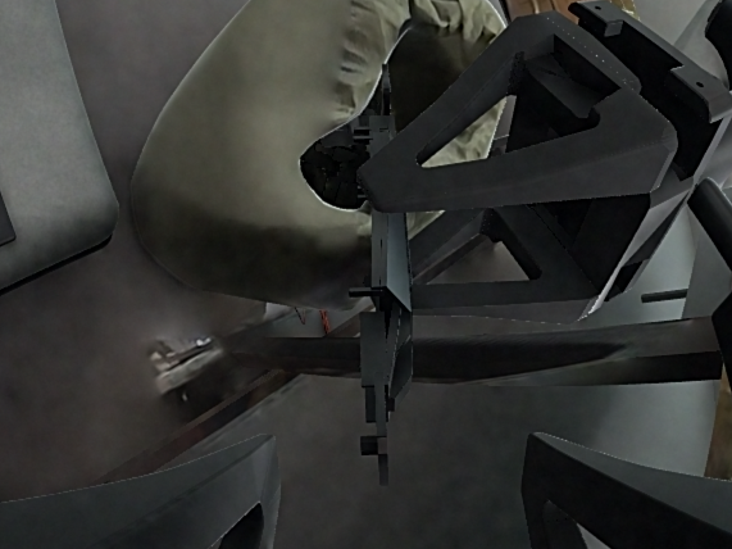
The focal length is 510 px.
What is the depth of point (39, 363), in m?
0.562
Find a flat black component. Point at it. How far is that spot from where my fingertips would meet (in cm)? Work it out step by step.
Where the fingertips would meet: at (401, 466), depth: about 9.0 cm
Flat black component: at (386, 271), depth: about 11.5 cm
Ahead = object depth - fingertip depth = 11.5 - 9.0 = 2.5 cm
Right of the fingertips: about -0.3 cm
Down from the fingertips: about -3.5 cm
Straight-line distance = sqrt(ahead^2 + right^2 + down^2) = sqrt(2.5^2 + (-0.3)^2 + (-3.5)^2) = 4.3 cm
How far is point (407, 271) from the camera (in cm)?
12.8
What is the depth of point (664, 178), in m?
0.137
